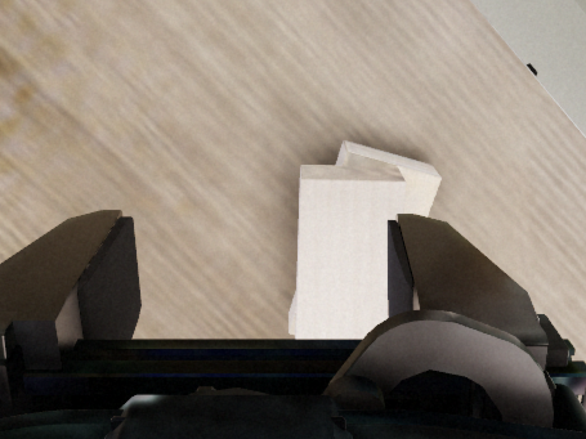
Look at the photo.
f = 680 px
What's the distance to the surface at (68, 438) from the camera position? The camera is 80mm from the surface at (68, 438).
camera to the surface at (75, 84) distance pls Depth: 203mm.
Between the surface at (497, 361) and the surface at (474, 251), how much farther out is the latter? Looks like 34mm.
Please tell me the depth of the surface at (238, 398) as seen from the camera. Around 82mm.
Give me the depth of the surface at (491, 59). It's about 201mm away.
For this image, determine the depth of the surface at (475, 272). Looks like 111mm.
how far the surface at (238, 398) from the surface at (474, 251) It's about 56mm.
